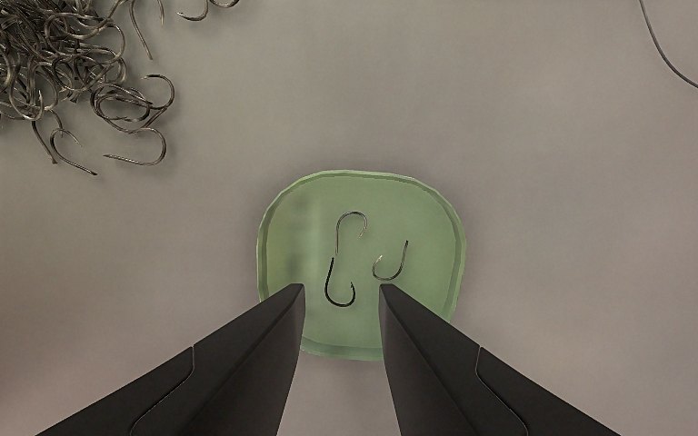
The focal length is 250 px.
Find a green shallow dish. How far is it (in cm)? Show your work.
Position in the image: (285, 255)
Opposite edges: (256, 257), (463, 273)
Apparent span = sqrt((463 - 256)^2 + (273 - 257)^2) = 208 px
Real span ≈ 6.7 cm
Depth = focal length * real span / apparent span = 250 * 6.7 / 208 = 8.1 cm
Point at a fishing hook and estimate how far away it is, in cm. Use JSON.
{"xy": [12, 85], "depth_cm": 6.7}
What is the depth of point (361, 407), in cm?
10.2
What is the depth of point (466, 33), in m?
0.067
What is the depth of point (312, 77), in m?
0.071
